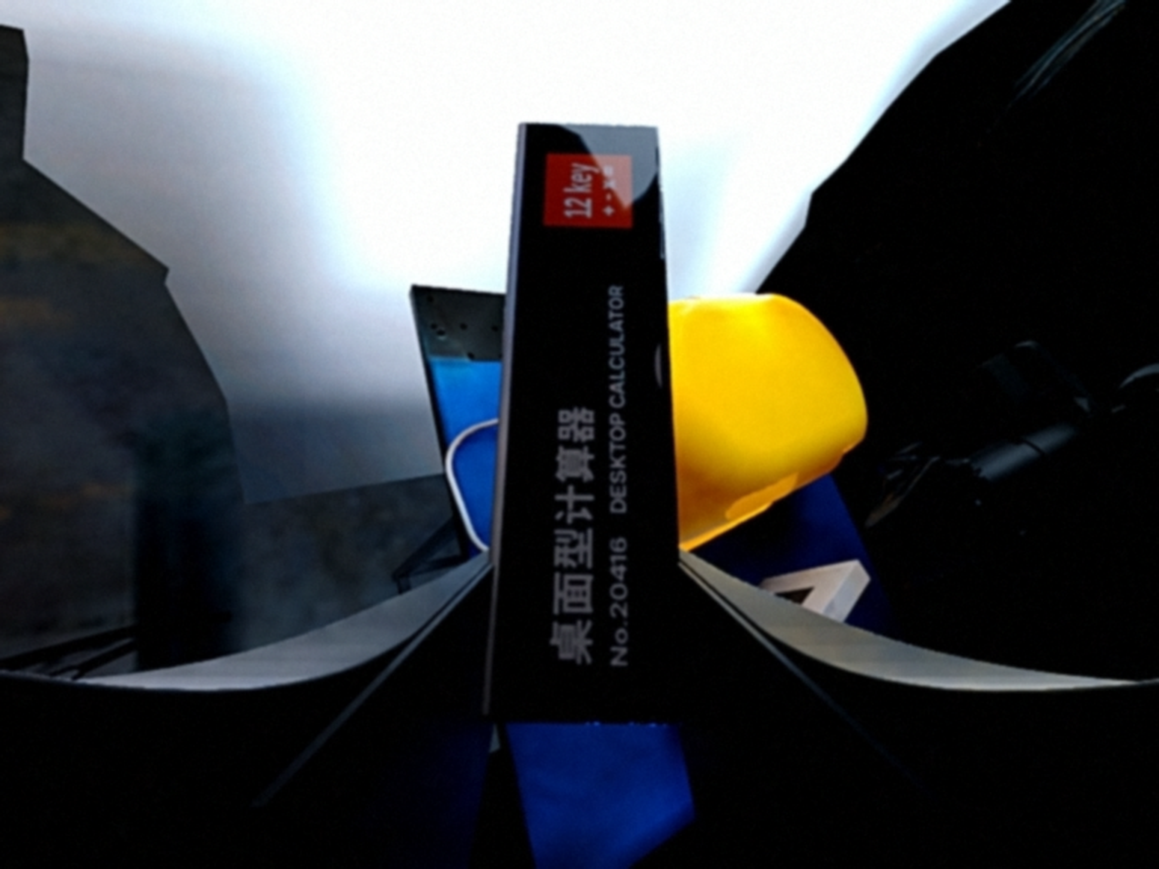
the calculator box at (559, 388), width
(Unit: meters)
about 0.036 m
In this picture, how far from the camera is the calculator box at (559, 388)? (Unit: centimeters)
about 10.0 cm
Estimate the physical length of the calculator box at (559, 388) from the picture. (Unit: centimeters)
about 13.3 cm
